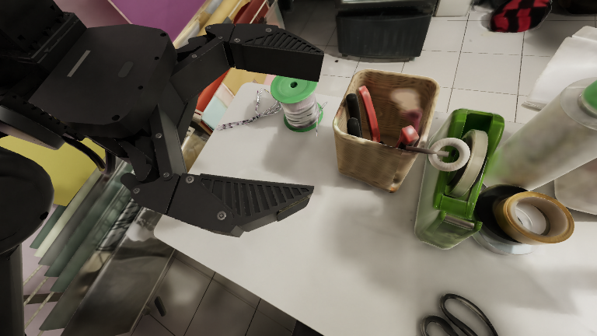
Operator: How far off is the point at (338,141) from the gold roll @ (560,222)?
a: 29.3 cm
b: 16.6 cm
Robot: a
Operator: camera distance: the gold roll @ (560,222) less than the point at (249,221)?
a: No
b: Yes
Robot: a
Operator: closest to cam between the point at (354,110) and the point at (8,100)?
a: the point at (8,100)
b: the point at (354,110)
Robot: a
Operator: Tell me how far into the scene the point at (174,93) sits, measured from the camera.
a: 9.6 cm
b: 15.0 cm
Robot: b
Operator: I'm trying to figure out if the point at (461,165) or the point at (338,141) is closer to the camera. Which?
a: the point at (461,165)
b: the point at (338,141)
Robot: a
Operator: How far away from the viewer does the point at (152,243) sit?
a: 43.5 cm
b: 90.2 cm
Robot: b
